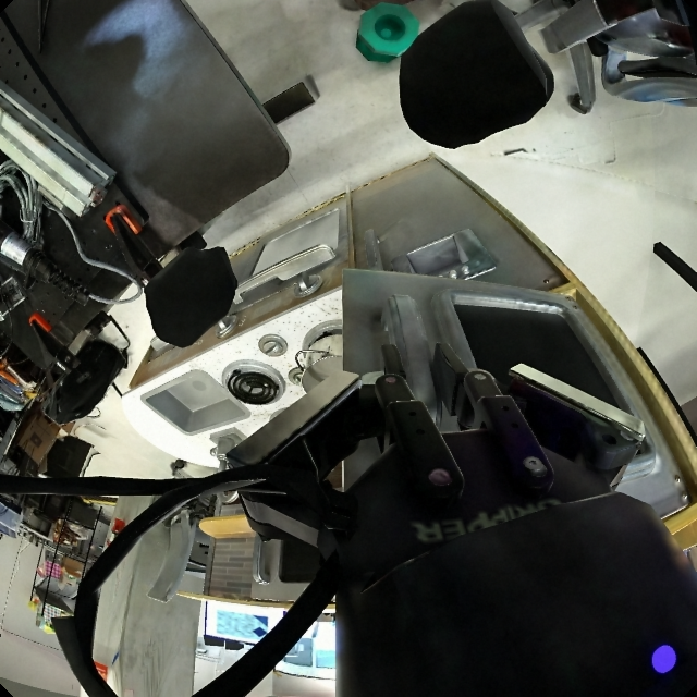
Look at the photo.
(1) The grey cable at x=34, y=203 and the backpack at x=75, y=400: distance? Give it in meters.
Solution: 1.310
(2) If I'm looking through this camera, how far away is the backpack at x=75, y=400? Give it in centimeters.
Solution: 111.8
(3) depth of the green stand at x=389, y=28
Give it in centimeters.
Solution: 50.8
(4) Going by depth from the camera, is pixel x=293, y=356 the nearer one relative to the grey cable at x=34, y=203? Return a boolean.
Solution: false
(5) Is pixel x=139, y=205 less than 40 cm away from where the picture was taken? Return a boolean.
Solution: true
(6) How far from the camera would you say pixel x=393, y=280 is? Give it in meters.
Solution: 0.274
